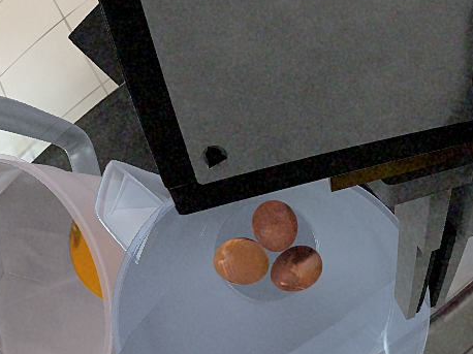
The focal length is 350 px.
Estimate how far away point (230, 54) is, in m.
0.049
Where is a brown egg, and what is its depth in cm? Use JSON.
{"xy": [283, 227], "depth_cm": 29.8}
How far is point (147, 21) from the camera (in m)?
0.044
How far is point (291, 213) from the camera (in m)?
0.307
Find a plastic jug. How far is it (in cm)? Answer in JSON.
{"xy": [16, 328], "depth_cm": 20.1}
